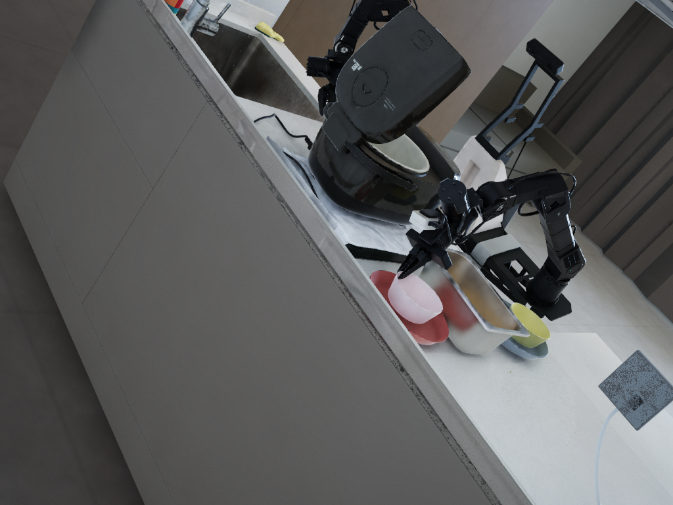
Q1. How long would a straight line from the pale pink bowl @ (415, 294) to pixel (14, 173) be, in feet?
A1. 5 feet

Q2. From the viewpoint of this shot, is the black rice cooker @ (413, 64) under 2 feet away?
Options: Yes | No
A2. No

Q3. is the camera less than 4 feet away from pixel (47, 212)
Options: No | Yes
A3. No

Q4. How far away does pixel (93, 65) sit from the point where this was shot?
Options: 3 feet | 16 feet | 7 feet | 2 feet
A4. 7 feet

